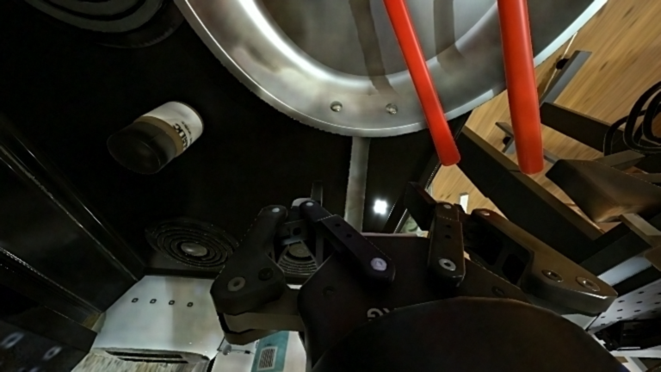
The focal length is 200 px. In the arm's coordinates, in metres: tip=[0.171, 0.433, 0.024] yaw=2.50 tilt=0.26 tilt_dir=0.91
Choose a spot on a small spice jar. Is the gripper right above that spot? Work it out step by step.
Small spice jar: pixel (176, 124)
Where the gripper would land: (356, 155)
Error right in the image ≈ -0.182 m
Error up in the image ≈ 0.024 m
Image right, in the arm's axes = (cos(yaw), sin(yaw)) = (cos(2.50), sin(2.50)) = (-0.801, 0.598)
Image up, in the arm's axes = (-sin(yaw), cos(yaw)) = (-0.598, -0.801)
Move = error right × image right + error up × image up = -0.182 × (-0.801, 0.598) + 0.024 × (-0.598, -0.801) = (0.131, -0.128) m
Target = tip + move = (0.171, 0.433) + (0.131, -0.128) = (0.302, 0.305) m
Distance to move = √(0.131² + (-0.128)²) = 0.183 m
Lined up (within 0.02 m)? 0.183 ≥ 0.02, so no
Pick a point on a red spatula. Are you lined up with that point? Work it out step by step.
Red spatula: pixel (441, 140)
Where the gripper would land: (356, 155)
Error right in the image ≈ 0.075 m
Error up in the image ≈ 0.027 m
Image right, in the arm's axes = (cos(yaw), sin(yaw)) = (cos(2.50), sin(2.50)) = (-0.801, 0.598)
Image up, in the arm's axes = (-sin(yaw), cos(yaw)) = (-0.598, -0.801)
Move = error right × image right + error up × image up = 0.075 × (-0.801, 0.598) + 0.027 × (-0.598, -0.801) = (-0.076, 0.023) m
Target = tip + move = (0.171, 0.433) + (-0.076, 0.023) = (0.095, 0.456) m
Distance to move = √((-0.076)² + 0.023²) = 0.079 m
Lined up (within 0.02 m)? 0.079 ≥ 0.02, so no
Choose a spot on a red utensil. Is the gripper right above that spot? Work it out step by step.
Red utensil: pixel (522, 46)
Where the gripper would land: (356, 155)
Error right in the image ≈ 0.106 m
Error up in the image ≈ 0.099 m
Image right, in the arm's axes = (cos(yaw), sin(yaw)) = (cos(2.50), sin(2.50)) = (-0.801, 0.598)
Image up, in the arm's axes = (-sin(yaw), cos(yaw)) = (-0.598, -0.801)
Move = error right × image right + error up × image up = 0.106 × (-0.801, 0.598) + 0.099 × (-0.598, -0.801) = (-0.144, -0.016) m
Target = tip + move = (0.171, 0.433) + (-0.144, -0.016) = (0.027, 0.417) m
Distance to move = √((-0.144)² + (-0.016)²) = 0.145 m
Lined up (within 0.02 m)? 0.145 ≥ 0.02, so no
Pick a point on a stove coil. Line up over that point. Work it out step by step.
Stove coil: pixel (203, 243)
Where the gripper would land: (356, 155)
Error right in the image ≈ -0.264 m
Error up in the image ≈ -0.230 m
Image right, in the arm's axes = (cos(yaw), sin(yaw)) = (cos(2.50), sin(2.50)) = (-0.801, 0.598)
Image up, in the arm's axes = (-sin(yaw), cos(yaw)) = (-0.598, -0.801)
Move = error right × image right + error up × image up = -0.264 × (-0.801, 0.598) + (-0.230) × (-0.598, -0.801) = (0.349, 0.026) m
Target = tip + move = (0.171, 0.433) + (0.349, 0.026) = (0.520, 0.459) m
Distance to move = √(0.349² + 0.026²) = 0.350 m
Already lined up (within 0.02 m)? 0.350 ≥ 0.02, so no
